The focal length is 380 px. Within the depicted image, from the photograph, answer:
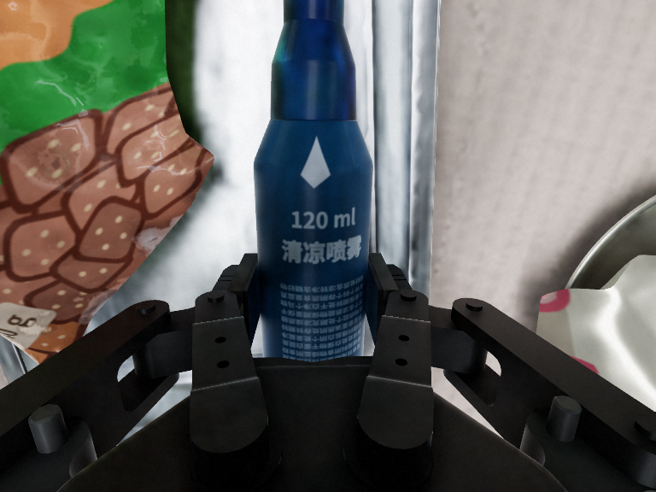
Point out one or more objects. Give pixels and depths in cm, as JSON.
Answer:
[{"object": "blue bottle", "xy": [318, 211], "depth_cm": 11.8}]

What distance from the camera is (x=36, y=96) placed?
0.094 metres

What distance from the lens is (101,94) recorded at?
0.105 metres

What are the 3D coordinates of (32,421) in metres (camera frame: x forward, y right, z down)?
(0.069, -0.054, 0.032)

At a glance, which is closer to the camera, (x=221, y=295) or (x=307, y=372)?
(x=307, y=372)

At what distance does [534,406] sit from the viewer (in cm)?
8.6

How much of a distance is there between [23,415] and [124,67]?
3.56 inches

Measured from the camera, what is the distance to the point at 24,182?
0.321 ft

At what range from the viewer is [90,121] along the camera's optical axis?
0.105m

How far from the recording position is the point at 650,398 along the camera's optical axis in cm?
13.9

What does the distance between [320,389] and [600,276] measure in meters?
0.169

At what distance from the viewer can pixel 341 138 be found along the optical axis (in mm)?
117

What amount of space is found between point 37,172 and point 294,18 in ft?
0.271

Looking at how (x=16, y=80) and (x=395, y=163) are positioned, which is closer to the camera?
(x=16, y=80)

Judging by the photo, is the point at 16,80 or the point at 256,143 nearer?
the point at 16,80

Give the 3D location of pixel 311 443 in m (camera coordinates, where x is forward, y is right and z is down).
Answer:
(0.066, -0.003, 0.035)

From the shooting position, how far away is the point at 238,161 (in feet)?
0.515

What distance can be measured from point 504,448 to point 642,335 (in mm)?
112
